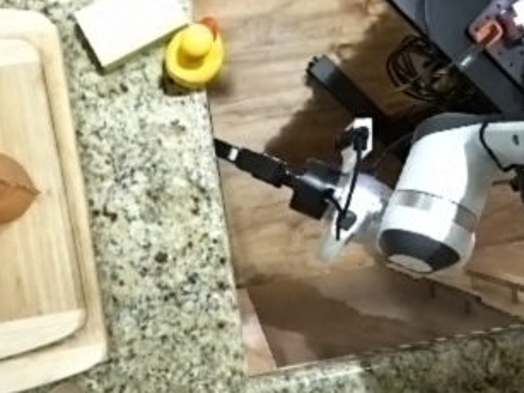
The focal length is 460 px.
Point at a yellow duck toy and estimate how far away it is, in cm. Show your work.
Pixel: (186, 65)
Edges: (167, 71), (221, 41)
Span in the image = sqrt((221 - 167)**2 + (71 - 41)**2) = 62 px
Real span ~ 7.3 cm
Distance from the camera = focal length * real span / span in the image = 460 * 7.3 / 62 = 54.2 cm
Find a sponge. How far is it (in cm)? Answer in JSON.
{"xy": [120, 28], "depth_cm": 53.2}
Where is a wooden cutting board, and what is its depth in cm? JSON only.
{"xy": [60, 352], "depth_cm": 53.6}
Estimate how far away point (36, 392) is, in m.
0.549
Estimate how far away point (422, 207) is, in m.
0.488
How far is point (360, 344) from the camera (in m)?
0.739
